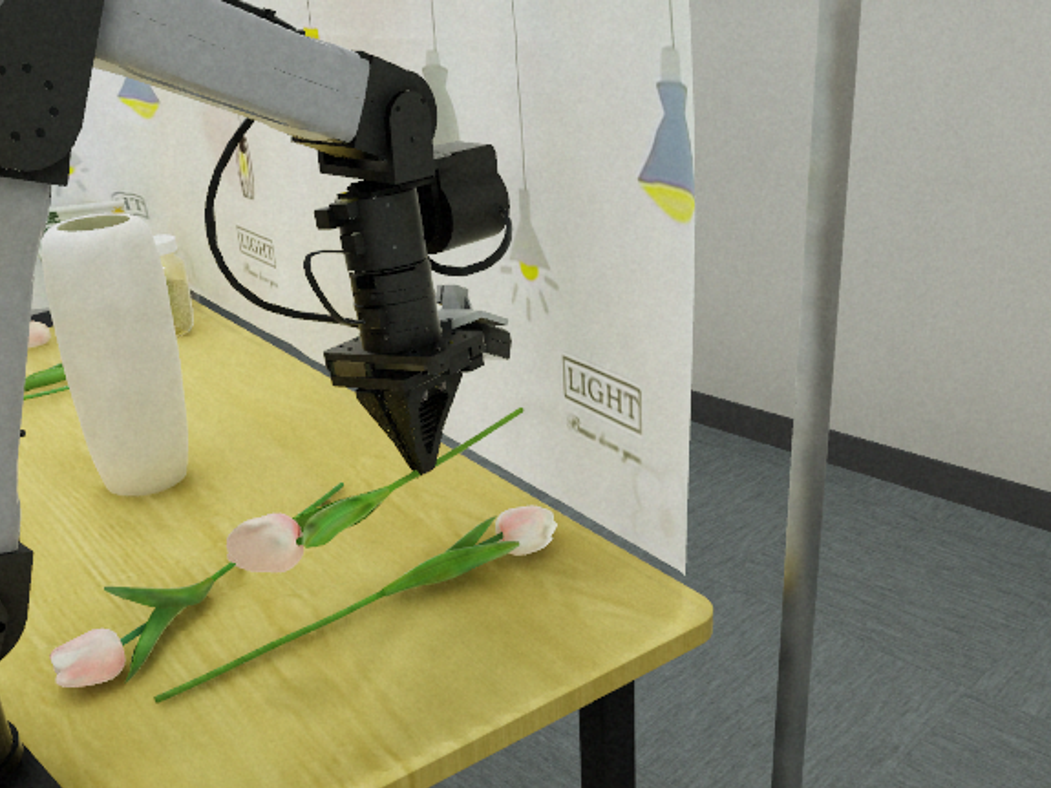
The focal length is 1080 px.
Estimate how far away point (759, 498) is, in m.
2.407
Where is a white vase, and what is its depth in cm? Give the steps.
Pixel: (117, 412)
Opposite edges: (91, 215), (147, 495)
Size in the image = √((147 - 91)² + (495 - 215)²) = 286 px
True size ≈ 24.7 cm
Distance = focal length × true size / size in the image = 1080 × 24.7 / 286 = 93.3 cm
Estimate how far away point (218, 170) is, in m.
0.763
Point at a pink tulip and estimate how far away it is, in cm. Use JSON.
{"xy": [95, 657], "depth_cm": 69.9}
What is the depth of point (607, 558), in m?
0.817
